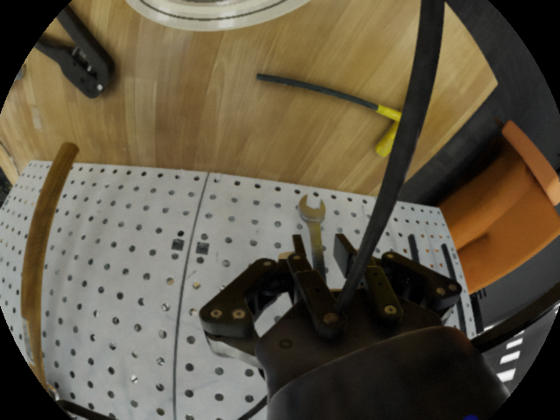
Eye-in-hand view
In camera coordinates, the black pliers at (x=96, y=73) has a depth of 4.4 inches.
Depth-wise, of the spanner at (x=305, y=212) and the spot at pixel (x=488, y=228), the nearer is the spanner at (x=305, y=212).
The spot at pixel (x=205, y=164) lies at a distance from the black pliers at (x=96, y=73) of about 6.9 inches.
